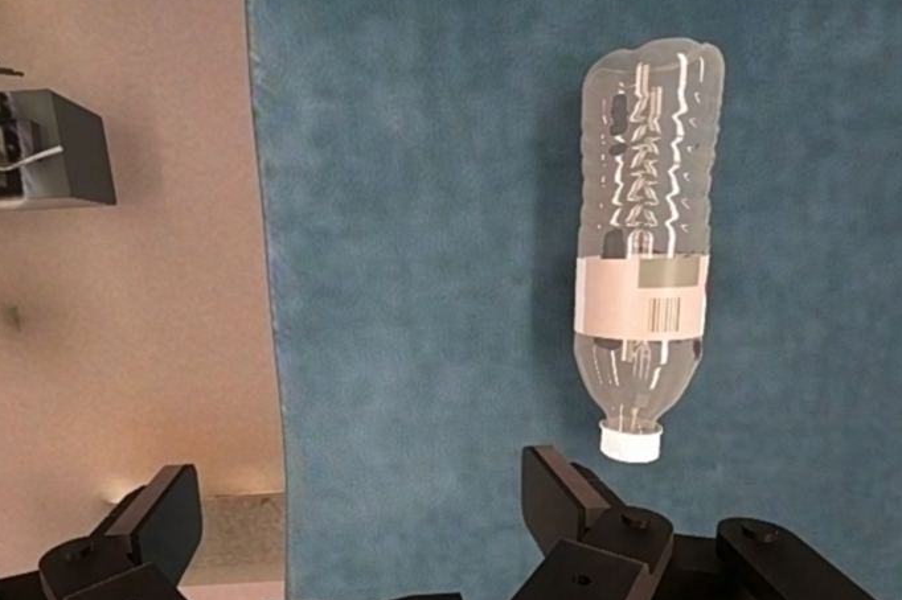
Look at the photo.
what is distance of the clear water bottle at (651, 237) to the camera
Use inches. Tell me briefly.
About 10.4 inches.
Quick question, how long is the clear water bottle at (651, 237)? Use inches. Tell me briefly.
7.7 inches or so.
